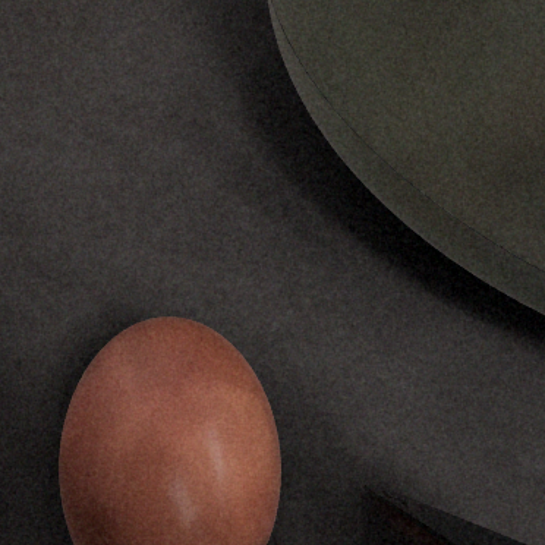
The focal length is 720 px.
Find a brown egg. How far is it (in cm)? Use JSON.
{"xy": [202, 523], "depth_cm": 11.5}
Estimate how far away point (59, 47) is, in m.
0.23
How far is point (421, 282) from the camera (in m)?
0.18
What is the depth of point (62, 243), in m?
0.19
